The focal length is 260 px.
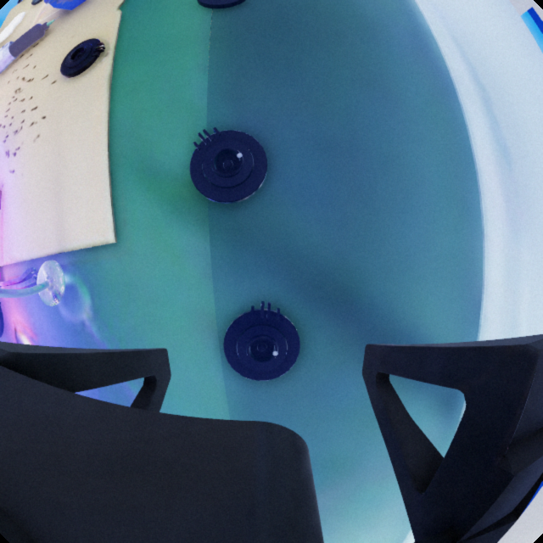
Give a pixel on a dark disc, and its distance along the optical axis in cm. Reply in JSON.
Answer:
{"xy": [236, 166], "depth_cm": 16.8}

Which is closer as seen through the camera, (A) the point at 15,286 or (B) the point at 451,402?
(A) the point at 15,286

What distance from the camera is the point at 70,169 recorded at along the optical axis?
0.161m

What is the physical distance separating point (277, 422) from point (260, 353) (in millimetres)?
68

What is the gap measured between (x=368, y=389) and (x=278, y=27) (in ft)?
0.926

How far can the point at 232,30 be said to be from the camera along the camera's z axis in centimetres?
16.2

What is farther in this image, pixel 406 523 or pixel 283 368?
pixel 406 523

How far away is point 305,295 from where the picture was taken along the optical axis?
0.602ft

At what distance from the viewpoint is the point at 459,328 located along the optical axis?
195 millimetres

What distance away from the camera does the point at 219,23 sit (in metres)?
0.160

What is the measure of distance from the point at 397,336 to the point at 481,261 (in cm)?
11.6

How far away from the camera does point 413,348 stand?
63 millimetres

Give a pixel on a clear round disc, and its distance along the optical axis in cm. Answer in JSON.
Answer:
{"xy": [53, 271], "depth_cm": 15.4}

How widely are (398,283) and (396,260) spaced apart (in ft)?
0.062

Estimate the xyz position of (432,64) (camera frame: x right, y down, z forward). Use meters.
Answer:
(0.170, -0.220, 0.175)

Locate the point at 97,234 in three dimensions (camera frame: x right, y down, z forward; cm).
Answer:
(-13.3, -2.8, 16.7)

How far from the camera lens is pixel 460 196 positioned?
18.6 cm

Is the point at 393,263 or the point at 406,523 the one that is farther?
the point at 406,523

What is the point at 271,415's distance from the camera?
18.9cm
